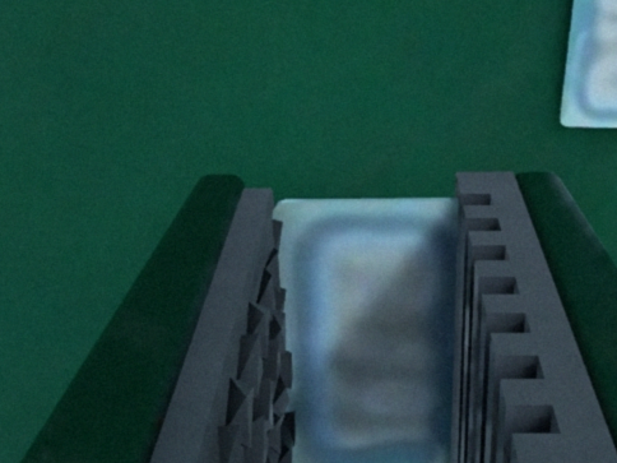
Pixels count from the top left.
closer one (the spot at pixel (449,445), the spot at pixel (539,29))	spot at pixel (449,445)
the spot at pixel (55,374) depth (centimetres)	14.3
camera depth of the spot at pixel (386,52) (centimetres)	11.9
